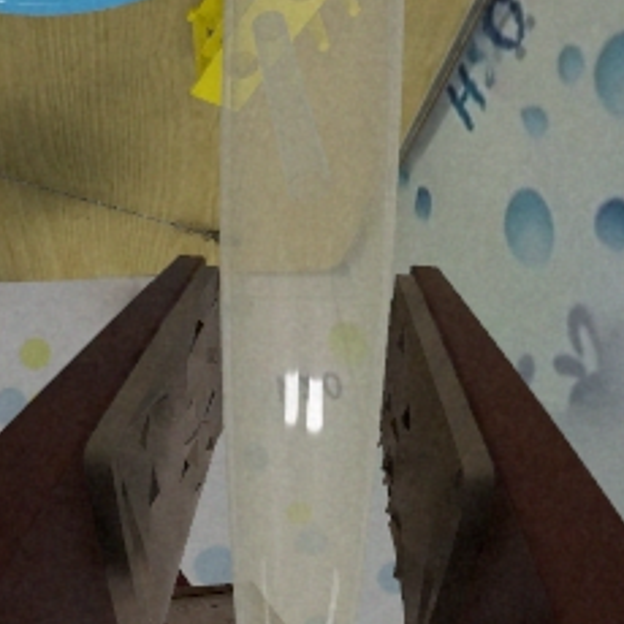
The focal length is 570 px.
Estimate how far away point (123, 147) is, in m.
0.470
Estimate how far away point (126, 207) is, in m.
0.535
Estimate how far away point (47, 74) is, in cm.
38.7
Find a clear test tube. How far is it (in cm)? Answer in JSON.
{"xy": [286, 283], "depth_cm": 5.5}
